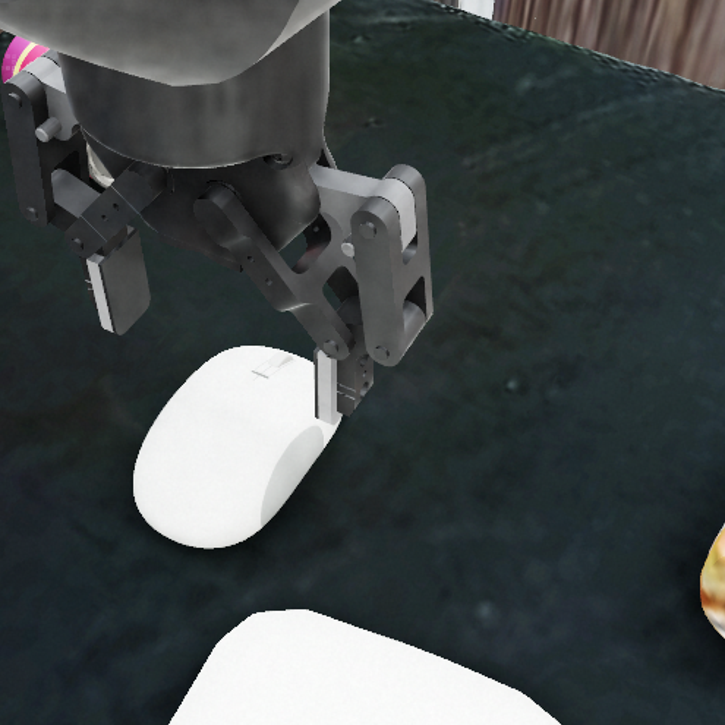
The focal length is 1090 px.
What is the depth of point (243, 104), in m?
0.28
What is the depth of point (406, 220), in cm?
31.3
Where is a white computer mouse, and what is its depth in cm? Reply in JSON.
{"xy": [255, 437], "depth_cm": 41.2}
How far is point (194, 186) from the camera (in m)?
0.33
